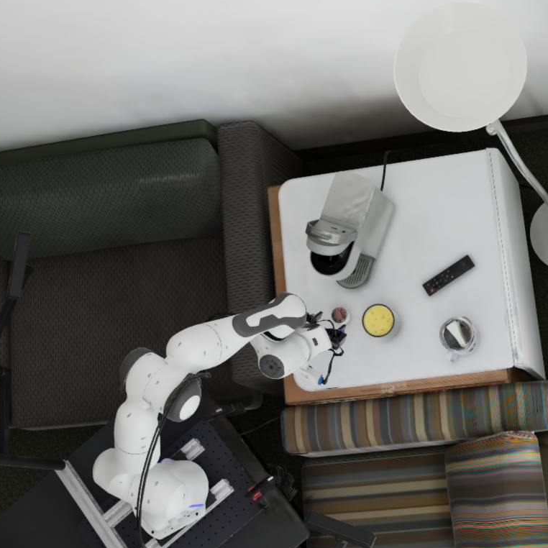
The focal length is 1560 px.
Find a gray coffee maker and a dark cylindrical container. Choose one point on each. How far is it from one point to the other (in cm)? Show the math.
Gray coffee maker: pixel (349, 262), depth ≈ 410.0 cm
Dark cylindrical container: pixel (380, 328), depth ≈ 420.7 cm
Difference across the image ≈ 20.9 cm
Depth difference = 420.7 − 410.0 = 10.7 cm
Distance = √(difference across the image² + depth difference²) = √(20.9² + 10.7²) = 23.5 cm
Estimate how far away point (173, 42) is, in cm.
389.6
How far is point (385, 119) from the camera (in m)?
4.823
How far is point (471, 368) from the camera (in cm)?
420.6
